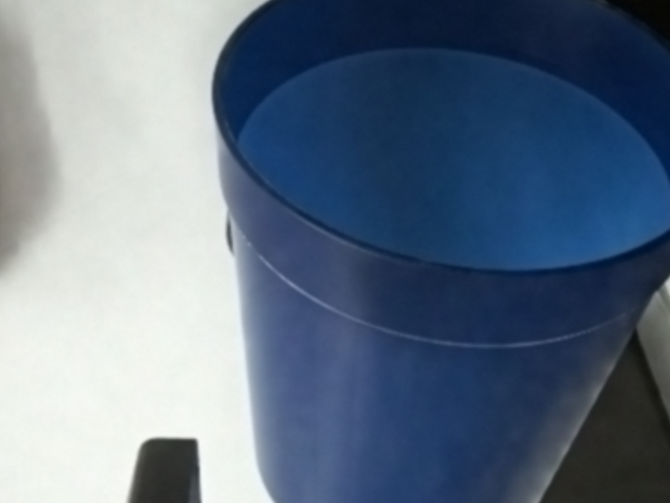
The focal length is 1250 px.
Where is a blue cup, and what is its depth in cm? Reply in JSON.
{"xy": [394, 273], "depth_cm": 16.1}
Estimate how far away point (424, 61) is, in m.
0.219
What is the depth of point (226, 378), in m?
0.283
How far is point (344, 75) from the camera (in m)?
0.216
